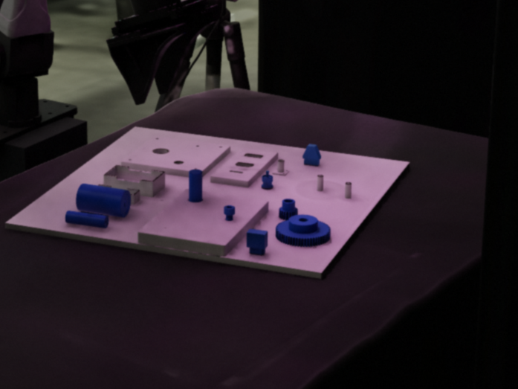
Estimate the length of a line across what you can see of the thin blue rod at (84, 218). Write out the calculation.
Physical size ≈ 5.1 cm
Edges: (65, 216), (108, 222)
Apparent size = √((108 - 65)² + (222 - 216)²) = 43 px
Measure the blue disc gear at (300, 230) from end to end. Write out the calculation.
Physical size ≈ 6.2 cm
Edges: (275, 230), (330, 230)
Apparent size = 330 - 275 = 55 px
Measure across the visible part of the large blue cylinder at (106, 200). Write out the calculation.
Physical size ≈ 6.5 cm
Edges: (76, 196), (130, 204)
Apparent size = √((130 - 76)² + (204 - 196)²) = 55 px
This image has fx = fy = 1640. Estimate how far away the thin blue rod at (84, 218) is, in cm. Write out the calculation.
Depth = focal length · physical size / apparent size = 1640 · 5.1 / 43 = 194.5 cm
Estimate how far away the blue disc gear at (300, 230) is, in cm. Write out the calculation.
Depth = focal length · physical size / apparent size = 1640 · 6.2 / 55 = 184.9 cm
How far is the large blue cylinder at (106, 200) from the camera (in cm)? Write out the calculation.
Depth = focal length · physical size / apparent size = 1640 · 6.5 / 55 = 193.8 cm
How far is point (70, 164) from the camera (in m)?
2.13
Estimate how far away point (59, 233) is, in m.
1.89
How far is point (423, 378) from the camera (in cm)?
173.3
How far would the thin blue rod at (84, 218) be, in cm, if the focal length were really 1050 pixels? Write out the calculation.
Depth = focal length · physical size / apparent size = 1050 · 5.1 / 43 = 124.5 cm
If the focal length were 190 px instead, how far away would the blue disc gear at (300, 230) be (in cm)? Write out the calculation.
Depth = focal length · physical size / apparent size = 190 · 6.2 / 55 = 21.4 cm
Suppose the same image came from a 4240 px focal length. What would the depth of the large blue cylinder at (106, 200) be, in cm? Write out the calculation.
Depth = focal length · physical size / apparent size = 4240 · 6.5 / 55 = 501.1 cm
